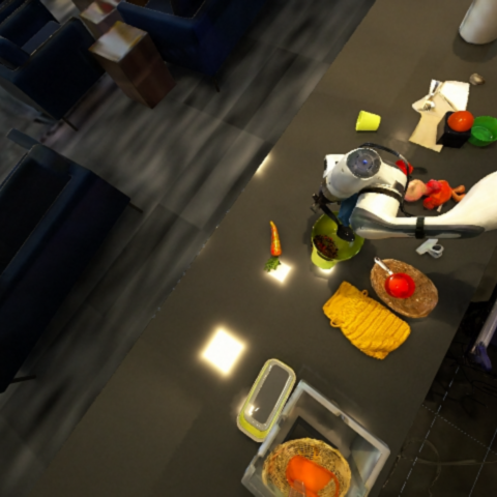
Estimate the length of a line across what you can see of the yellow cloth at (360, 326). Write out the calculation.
Real size ≈ 16.8 cm
Opposite edges: (350, 340), (379, 303)
Size in the image = √((379 - 350)² + (340 - 303)²) = 47 px
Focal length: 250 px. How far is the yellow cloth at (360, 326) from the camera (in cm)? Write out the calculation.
Depth = focal length × real size / size in the image = 250 × 16.8 / 47 = 89.4 cm
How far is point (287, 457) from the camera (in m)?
0.747
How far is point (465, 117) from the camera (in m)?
0.928
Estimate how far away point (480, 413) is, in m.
1.511
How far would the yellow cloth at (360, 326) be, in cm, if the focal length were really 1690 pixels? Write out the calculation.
Depth = focal length × real size / size in the image = 1690 × 16.8 / 47 = 604.1 cm
